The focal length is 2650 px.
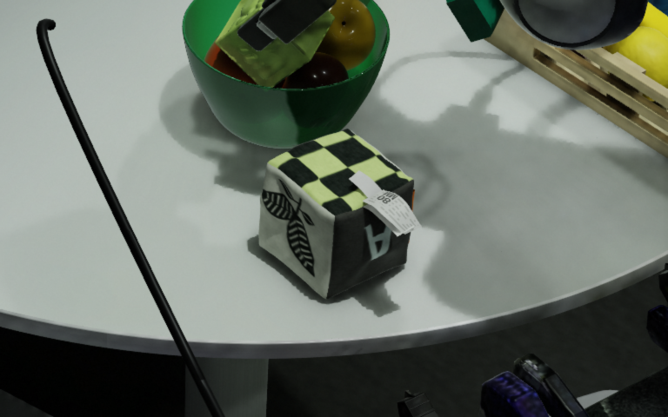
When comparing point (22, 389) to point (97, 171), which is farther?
point (22, 389)

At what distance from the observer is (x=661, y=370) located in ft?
5.715

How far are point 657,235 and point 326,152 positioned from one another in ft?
0.847

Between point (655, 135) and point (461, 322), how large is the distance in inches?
10.13

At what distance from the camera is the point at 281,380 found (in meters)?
2.866

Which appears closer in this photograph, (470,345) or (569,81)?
(569,81)

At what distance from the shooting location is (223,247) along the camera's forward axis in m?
1.891

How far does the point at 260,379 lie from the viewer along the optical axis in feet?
8.172

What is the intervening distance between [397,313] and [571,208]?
18.0 centimetres

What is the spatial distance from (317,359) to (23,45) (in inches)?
35.68

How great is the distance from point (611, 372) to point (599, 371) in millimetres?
13

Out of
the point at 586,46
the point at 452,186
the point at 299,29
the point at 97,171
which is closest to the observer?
the point at 97,171

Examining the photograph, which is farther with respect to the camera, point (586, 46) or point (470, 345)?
point (470, 345)

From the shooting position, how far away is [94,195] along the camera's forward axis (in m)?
1.927

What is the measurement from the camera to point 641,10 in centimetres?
167.4

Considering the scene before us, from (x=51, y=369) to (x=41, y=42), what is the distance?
1.819 metres

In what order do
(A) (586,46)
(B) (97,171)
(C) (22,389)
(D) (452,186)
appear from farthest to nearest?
(C) (22,389) > (D) (452,186) > (A) (586,46) > (B) (97,171)

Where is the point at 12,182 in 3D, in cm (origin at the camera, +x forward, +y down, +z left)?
(193.5, -1.9, 23.4)

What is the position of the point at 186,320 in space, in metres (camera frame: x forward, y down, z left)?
(1.828, 0.077, 0.102)

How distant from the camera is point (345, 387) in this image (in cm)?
286.2

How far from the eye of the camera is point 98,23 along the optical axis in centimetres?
209.4

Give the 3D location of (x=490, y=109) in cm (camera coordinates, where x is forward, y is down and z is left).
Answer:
(203.4, -7.6, -12.0)

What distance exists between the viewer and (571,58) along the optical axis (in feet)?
6.674
